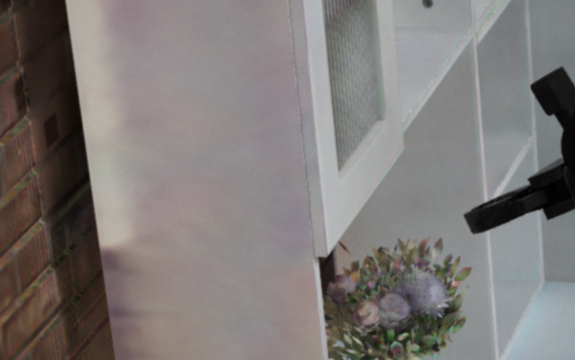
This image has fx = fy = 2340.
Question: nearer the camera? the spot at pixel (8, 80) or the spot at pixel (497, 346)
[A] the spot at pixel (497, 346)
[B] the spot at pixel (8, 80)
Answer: B

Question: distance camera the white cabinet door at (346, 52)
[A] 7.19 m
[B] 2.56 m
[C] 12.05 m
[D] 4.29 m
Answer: B

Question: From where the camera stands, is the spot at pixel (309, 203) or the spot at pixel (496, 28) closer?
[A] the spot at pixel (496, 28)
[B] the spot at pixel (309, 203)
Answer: B

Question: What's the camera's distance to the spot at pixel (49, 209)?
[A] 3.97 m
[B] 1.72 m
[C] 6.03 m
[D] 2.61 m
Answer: D

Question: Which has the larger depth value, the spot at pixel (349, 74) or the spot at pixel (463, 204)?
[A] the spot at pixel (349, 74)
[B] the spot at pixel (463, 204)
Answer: B

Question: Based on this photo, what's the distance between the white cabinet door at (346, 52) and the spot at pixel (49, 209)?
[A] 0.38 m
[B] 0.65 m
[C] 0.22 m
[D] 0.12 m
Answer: A

